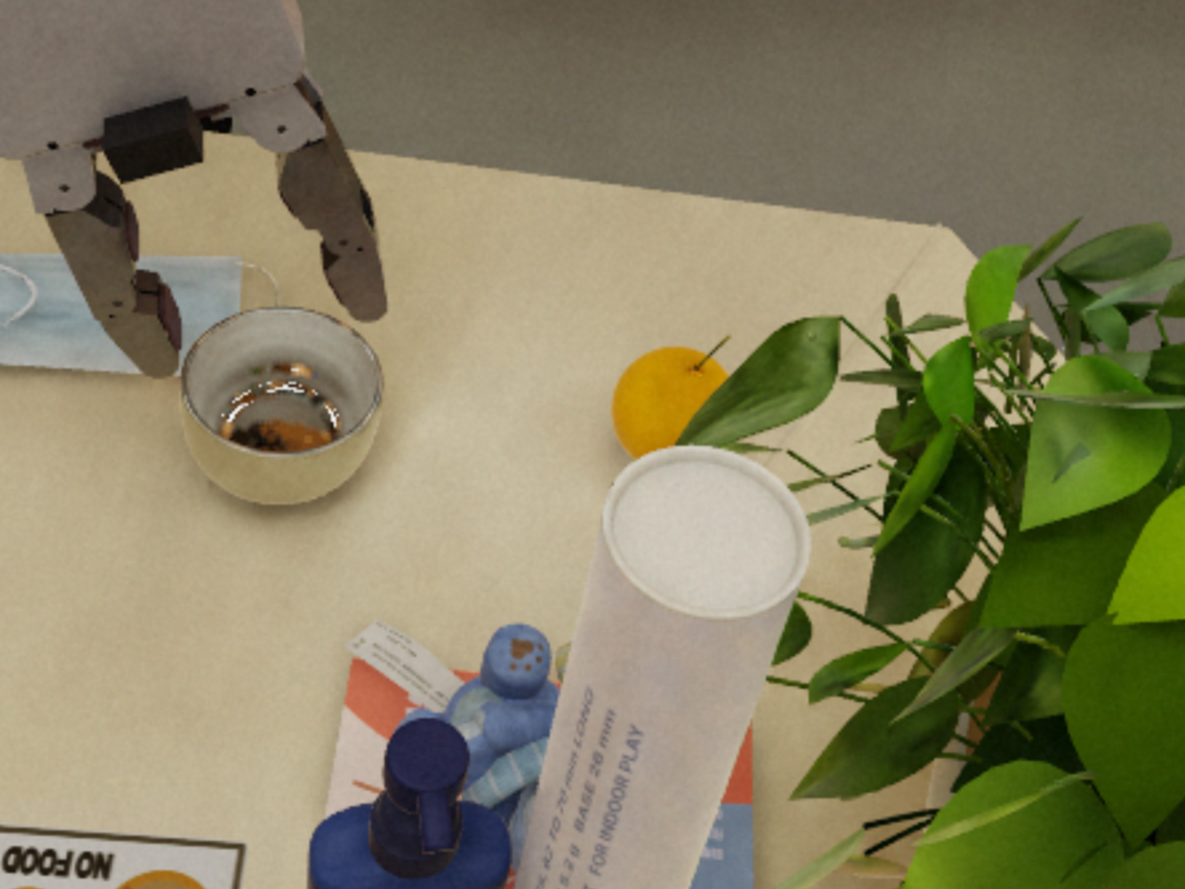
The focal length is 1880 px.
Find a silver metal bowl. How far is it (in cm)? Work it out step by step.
Location: (286, 404)
Edge pixels: (179, 405), (381, 405)
Apparent span = 381 - 179 = 202 px
Physical span ≈ 10.8 cm
Distance from the camera = focal length * physical span / apparent span = 1880 * 10.8 / 202 = 100.5 cm
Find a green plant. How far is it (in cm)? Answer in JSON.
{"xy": [1127, 794], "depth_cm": 66.4}
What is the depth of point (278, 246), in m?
1.197
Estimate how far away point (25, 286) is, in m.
1.126
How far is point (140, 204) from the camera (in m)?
1.204
